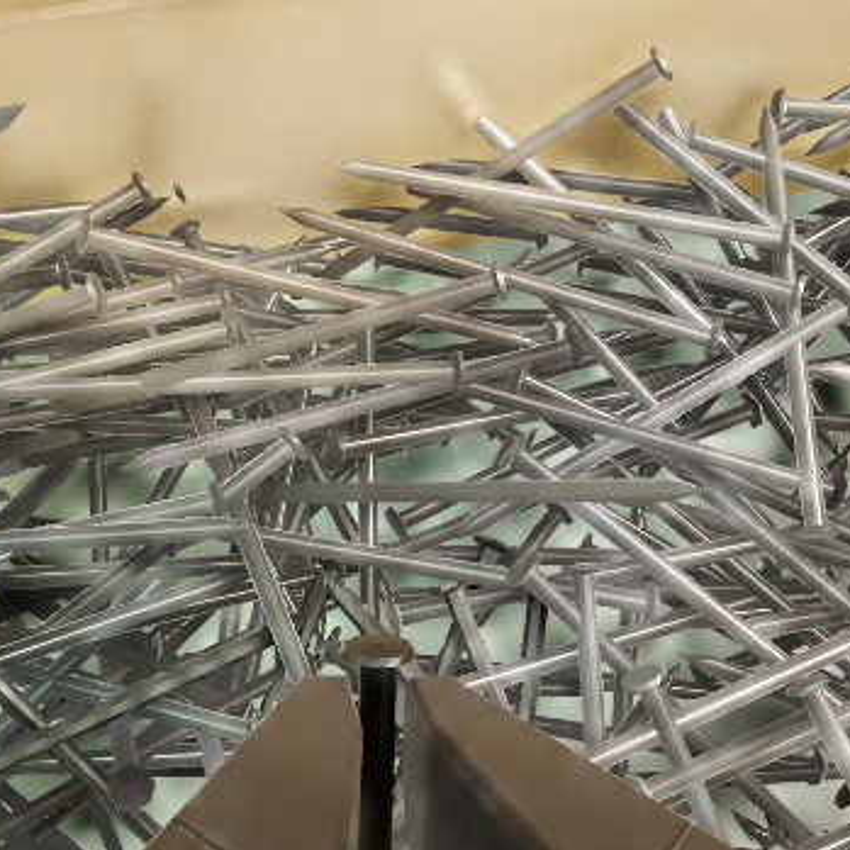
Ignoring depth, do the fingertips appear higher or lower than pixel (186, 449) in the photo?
lower

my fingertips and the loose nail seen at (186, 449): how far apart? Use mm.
83

